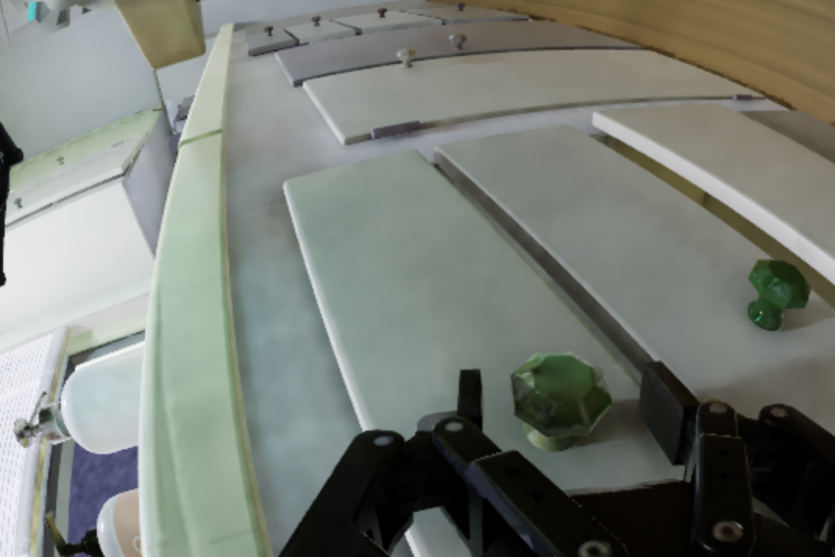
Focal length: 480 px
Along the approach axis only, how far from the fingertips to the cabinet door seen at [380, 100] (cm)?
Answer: 39.2 cm
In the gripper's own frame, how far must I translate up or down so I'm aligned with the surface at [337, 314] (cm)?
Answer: up: 1.1 cm
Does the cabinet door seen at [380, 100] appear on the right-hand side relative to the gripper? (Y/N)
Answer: N
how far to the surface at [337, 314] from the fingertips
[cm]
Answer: 11.0 cm
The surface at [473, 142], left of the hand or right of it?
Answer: left
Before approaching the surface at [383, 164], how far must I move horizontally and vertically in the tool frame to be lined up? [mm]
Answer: left: 95 mm and up: 85 mm
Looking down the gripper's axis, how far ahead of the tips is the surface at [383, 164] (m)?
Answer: 0.208 m
